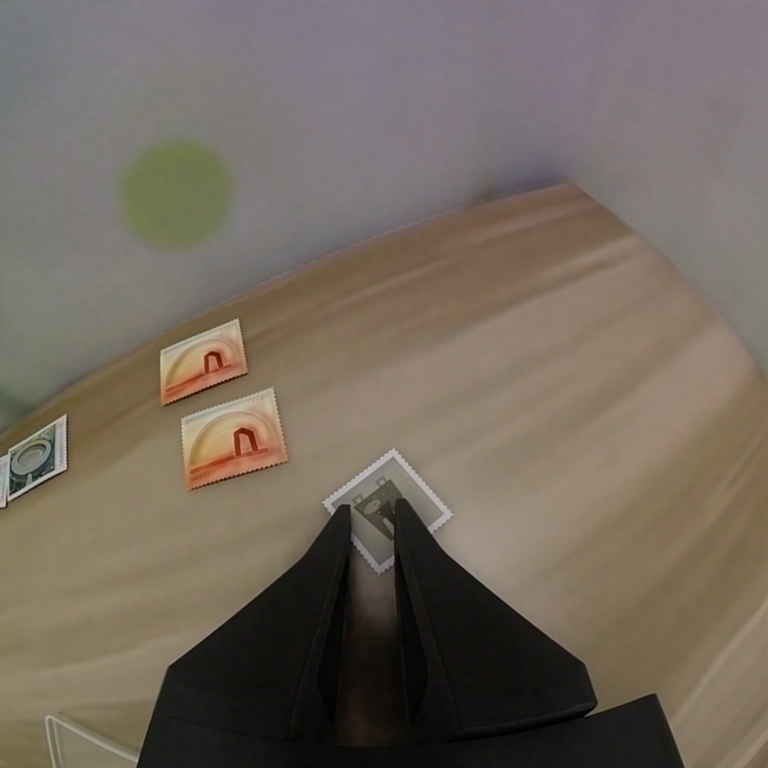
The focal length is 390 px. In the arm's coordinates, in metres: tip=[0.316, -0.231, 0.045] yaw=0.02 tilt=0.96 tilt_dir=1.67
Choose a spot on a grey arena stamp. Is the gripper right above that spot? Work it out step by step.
Grey arena stamp: at (35, 465)
Spot straight below the gripper: (373, 518)
Error right in the picture ≈ -0.165 m
Error up in the picture ≈ 0.009 m
Picture right, in the arm's axes = (cos(yaw), sin(yaw)) = (cos(0.02), sin(0.02)) = (1.000, 0.020)
Picture up, in the arm's axes = (-sin(yaw), cos(yaw)) = (-0.020, 1.000)
Move = error right × picture right + error up × picture up = -0.165 × (1.000, 0.020) + 0.009 × (-0.020, 1.000) = (-0.165, 0.006) m
Goal = tip + move = (0.316, -0.231) + (-0.165, 0.006) = (0.151, -0.225) m
Length of the move = √((-0.165)² + 0.006²) = 0.165 m
Lined up (within 0.02 m)? 0.165 ≥ 0.02, so no
